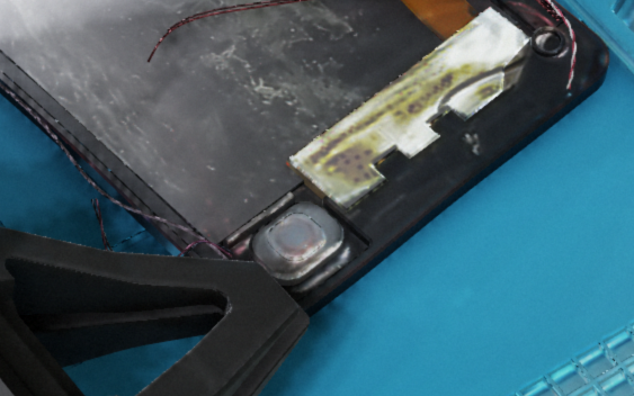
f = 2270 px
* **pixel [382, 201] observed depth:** 0.514 meters
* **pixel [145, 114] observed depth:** 0.527 meters
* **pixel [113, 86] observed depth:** 0.532 meters
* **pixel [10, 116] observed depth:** 0.530 meters
